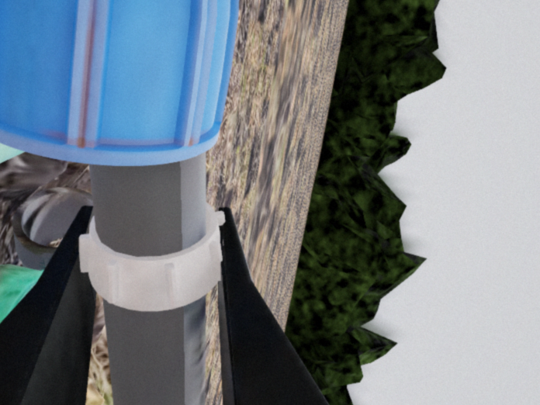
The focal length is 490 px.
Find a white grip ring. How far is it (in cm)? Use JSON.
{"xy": [186, 274], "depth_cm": 10.9}
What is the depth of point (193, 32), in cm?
8.3
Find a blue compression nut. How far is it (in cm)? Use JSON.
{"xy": [70, 45], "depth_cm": 7.7}
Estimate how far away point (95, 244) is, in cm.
11.1
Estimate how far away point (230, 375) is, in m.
0.093
